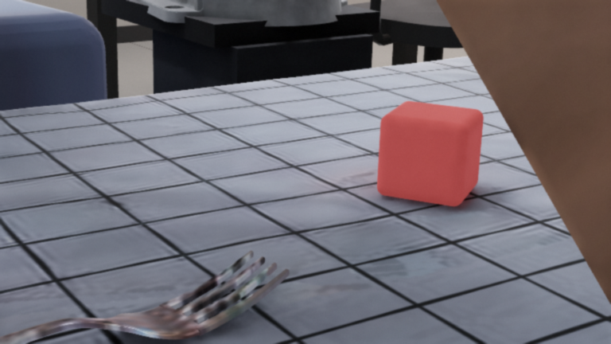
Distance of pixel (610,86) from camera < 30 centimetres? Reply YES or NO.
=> YES
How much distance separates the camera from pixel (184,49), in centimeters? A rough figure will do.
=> roughly 84 centimetres
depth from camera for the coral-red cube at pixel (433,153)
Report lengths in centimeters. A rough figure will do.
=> roughly 42 centimetres
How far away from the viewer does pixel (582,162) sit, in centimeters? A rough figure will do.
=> roughly 14 centimetres
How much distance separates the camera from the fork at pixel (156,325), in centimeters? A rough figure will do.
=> roughly 30 centimetres
